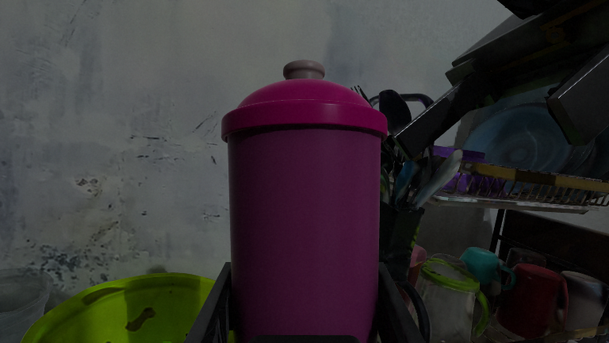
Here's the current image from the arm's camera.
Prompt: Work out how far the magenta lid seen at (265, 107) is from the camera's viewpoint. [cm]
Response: 11.0

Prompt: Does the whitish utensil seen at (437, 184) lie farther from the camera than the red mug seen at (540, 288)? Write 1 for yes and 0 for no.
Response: 0

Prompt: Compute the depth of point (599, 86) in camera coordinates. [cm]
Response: 10.2

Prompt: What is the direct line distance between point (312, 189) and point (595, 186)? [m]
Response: 0.496

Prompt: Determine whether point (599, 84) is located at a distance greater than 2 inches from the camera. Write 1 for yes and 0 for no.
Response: 1

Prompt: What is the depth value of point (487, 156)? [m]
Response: 0.566

